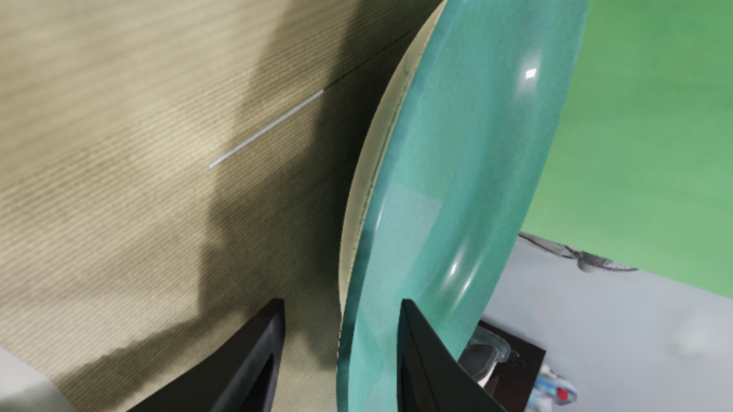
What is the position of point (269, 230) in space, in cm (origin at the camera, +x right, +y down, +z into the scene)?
(-2.8, 0.7, 11.8)

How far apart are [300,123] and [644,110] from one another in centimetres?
30.5

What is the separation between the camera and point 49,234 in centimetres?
6.9

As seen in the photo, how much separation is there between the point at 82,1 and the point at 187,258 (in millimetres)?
55

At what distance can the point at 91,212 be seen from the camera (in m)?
0.074

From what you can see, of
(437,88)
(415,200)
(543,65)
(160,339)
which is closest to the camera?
(160,339)

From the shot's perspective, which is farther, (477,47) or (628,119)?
(628,119)

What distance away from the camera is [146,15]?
7.1 cm

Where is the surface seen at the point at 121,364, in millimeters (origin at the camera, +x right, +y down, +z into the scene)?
(-55, 35, 90)

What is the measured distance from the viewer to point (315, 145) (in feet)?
0.404

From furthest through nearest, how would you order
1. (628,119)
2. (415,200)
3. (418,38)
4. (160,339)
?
(628,119), (415,200), (418,38), (160,339)

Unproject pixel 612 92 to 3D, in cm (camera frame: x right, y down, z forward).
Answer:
(18.7, -8.6, 31.5)

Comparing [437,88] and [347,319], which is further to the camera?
[437,88]

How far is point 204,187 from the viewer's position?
0.307 ft

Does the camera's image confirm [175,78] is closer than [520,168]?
Yes

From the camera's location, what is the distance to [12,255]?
0.065 metres

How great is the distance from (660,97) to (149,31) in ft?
1.125

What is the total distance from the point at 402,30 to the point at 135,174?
10.3cm

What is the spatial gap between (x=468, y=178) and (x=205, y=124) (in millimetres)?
196

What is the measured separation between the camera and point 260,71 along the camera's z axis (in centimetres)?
9.6

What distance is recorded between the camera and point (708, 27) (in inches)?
10.40

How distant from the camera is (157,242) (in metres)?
0.088
